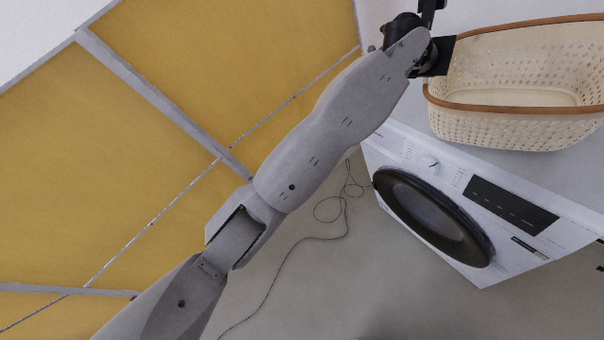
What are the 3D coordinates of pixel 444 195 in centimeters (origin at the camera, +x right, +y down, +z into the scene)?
(42.9, 7.8, 63.1)

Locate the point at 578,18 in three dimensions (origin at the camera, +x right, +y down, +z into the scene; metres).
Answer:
(0.503, -0.275, 0.379)

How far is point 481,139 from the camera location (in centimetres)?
44.5

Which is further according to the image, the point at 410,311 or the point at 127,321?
the point at 410,311

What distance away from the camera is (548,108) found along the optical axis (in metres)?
0.32

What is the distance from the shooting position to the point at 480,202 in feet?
1.70

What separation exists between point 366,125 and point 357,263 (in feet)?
3.82

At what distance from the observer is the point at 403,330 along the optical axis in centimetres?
102.0

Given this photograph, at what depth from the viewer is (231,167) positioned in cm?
121.2

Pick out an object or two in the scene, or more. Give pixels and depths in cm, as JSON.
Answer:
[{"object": "cream laundry basket", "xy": [537, 115], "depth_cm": 34.7}]

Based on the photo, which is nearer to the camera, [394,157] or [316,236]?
[394,157]

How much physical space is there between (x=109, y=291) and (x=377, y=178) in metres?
1.47

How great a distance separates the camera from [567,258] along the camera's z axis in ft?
3.04

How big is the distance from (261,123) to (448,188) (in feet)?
2.96

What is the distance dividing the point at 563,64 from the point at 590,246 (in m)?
1.03

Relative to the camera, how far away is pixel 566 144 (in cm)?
38.3

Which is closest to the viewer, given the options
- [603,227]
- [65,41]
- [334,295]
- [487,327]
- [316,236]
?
[603,227]

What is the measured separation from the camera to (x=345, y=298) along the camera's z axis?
1.19 m
